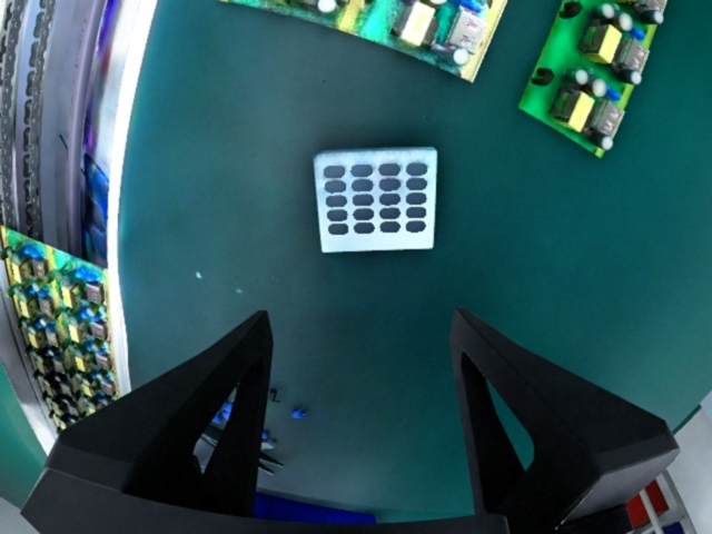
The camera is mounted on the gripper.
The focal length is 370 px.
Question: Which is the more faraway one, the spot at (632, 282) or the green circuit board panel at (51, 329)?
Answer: green circuit board panel at (51, 329)

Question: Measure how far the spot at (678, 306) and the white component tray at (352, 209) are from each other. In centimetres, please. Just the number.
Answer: 21.4

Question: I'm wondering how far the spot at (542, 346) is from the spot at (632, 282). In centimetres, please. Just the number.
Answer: 6.3

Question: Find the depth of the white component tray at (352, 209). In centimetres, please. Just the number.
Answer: 13.8

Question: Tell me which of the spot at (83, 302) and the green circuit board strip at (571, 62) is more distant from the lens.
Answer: spot at (83, 302)

